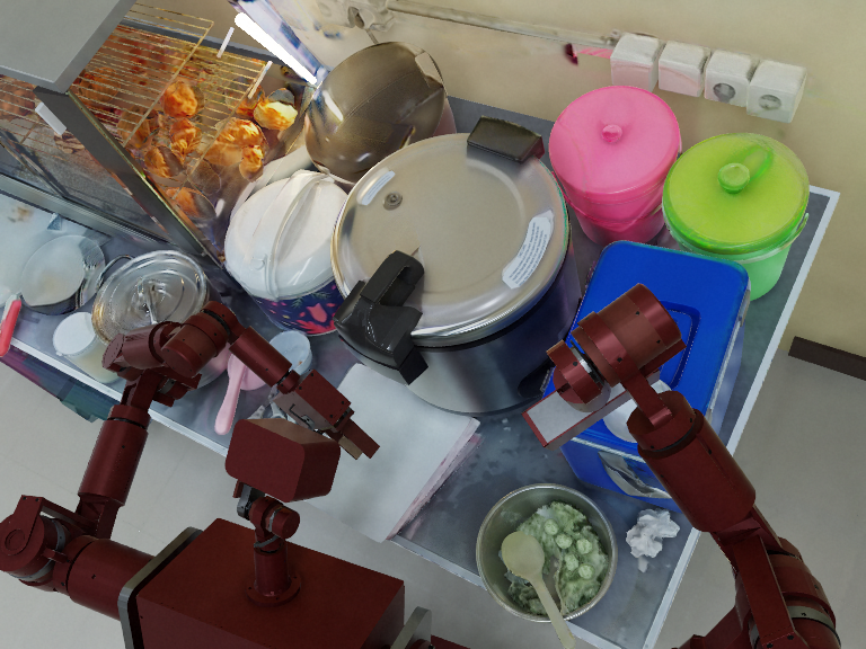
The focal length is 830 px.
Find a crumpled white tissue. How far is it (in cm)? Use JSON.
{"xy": [654, 531], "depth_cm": 130.3}
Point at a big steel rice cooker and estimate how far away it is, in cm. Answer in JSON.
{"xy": [479, 232], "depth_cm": 125.8}
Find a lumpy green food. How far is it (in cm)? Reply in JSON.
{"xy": [570, 593], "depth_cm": 126.6}
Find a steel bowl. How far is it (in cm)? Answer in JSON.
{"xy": [488, 547], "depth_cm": 132.4}
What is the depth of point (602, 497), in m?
1.376
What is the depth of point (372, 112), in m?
1.600
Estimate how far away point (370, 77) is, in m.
1.636
